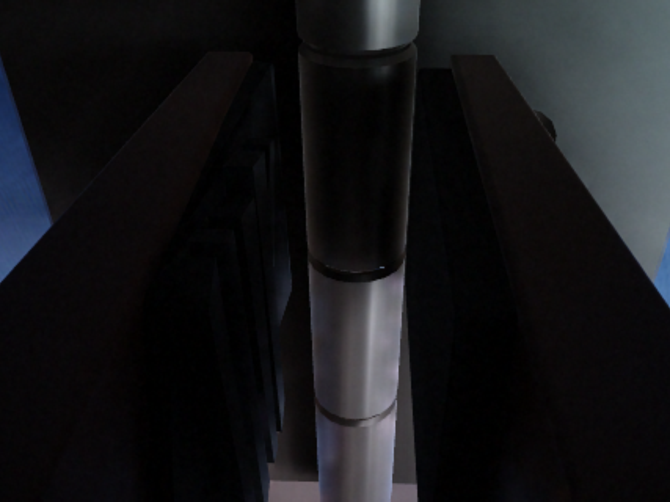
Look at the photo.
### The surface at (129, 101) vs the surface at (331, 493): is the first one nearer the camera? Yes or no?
yes

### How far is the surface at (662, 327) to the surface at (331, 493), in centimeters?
about 7.7cm

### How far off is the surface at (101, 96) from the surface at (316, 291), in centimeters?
about 3.2cm

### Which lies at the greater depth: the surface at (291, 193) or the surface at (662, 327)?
the surface at (291, 193)

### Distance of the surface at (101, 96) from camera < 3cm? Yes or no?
no

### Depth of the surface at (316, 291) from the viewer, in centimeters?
about 7.6cm

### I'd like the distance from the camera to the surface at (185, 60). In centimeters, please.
about 6.8cm

